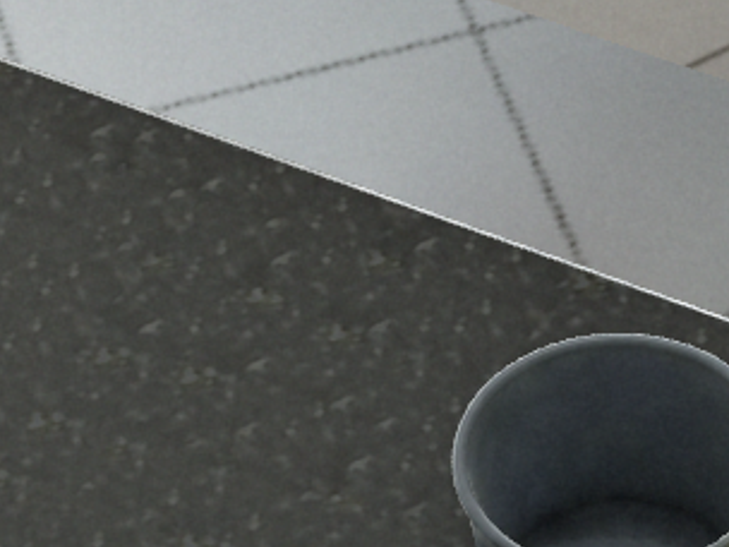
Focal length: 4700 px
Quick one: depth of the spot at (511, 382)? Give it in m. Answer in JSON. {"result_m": 1.30}
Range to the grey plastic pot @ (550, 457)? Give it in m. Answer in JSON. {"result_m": 1.33}
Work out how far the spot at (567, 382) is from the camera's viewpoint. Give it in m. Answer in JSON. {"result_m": 1.32}
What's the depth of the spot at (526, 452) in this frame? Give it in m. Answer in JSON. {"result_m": 1.32}
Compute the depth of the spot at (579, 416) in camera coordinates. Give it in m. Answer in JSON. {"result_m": 1.33}
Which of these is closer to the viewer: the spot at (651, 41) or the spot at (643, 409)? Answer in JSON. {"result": "spot at (643, 409)"}
